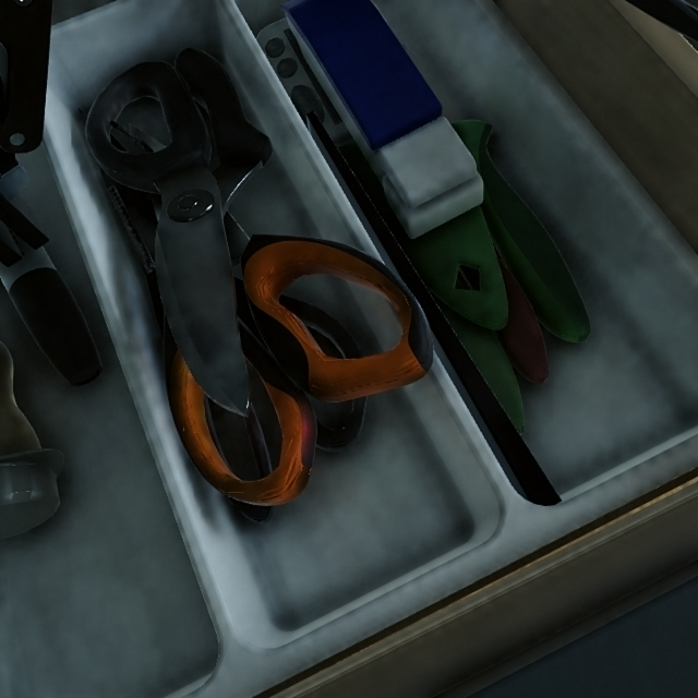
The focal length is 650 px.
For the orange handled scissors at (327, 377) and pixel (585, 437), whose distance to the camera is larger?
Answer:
pixel (585, 437)
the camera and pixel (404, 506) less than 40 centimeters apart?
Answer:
yes
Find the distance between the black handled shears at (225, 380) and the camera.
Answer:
19.6 centimeters
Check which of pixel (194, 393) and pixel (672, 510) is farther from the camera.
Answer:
pixel (194, 393)
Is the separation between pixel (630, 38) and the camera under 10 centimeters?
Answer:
no
